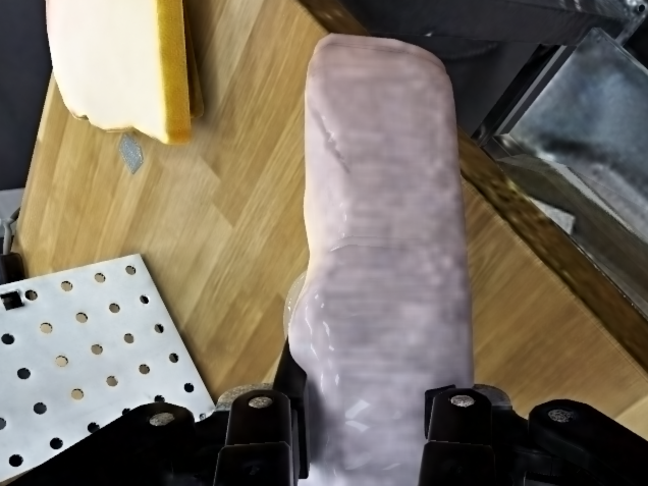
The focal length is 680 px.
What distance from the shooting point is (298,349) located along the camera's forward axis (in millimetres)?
154

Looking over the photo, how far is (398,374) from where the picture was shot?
5.65 inches

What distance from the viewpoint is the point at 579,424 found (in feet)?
0.400

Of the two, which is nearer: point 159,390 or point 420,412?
point 420,412

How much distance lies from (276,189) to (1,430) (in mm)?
226

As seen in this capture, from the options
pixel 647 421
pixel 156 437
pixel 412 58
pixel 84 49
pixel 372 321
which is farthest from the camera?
pixel 84 49

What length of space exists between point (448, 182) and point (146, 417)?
0.086 metres

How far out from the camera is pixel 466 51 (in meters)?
1.144

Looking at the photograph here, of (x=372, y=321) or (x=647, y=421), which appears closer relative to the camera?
(x=372, y=321)

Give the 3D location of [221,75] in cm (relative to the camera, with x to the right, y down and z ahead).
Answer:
(-6.4, -10.5, 44.5)

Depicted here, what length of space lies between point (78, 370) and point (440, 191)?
38.6 centimetres

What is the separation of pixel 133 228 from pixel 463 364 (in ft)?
1.457

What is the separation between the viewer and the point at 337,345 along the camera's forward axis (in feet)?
0.475

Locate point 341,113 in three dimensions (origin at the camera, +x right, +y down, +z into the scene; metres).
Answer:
(0.005, -0.031, 0.168)

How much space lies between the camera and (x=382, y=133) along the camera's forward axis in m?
0.166

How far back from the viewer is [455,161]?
16.9 centimetres

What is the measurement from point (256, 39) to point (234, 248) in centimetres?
13.7

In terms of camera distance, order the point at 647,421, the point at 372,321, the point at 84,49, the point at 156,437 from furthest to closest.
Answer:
the point at 84,49, the point at 647,421, the point at 372,321, the point at 156,437

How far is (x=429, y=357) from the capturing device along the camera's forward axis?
0.146m

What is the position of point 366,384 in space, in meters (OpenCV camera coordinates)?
(0.009, 0.030, 0.143)

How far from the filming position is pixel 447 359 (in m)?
0.147

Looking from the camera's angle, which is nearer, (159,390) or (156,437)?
(156,437)

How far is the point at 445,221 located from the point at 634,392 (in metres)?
0.191
